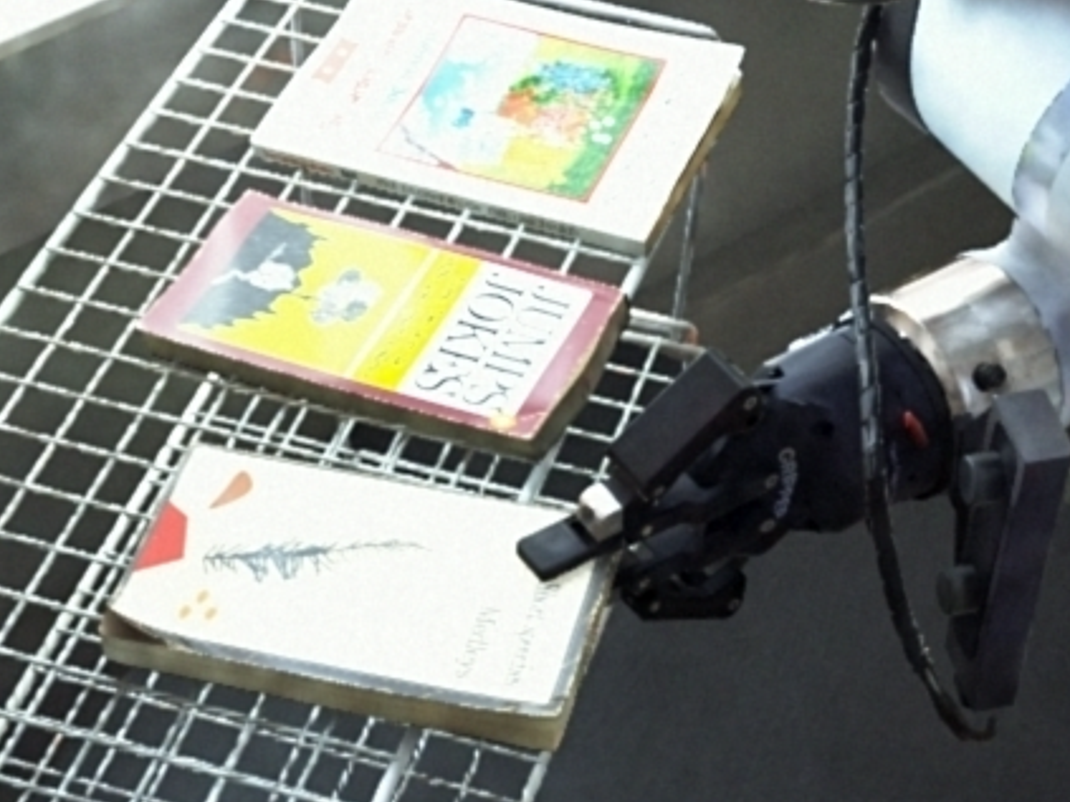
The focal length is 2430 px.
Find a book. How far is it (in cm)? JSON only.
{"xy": [522, 130], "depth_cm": 111.5}
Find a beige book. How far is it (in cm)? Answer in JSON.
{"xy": [307, 605], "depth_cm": 90.9}
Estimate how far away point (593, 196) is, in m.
1.083
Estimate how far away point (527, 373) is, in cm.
99.8
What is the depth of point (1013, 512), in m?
0.914
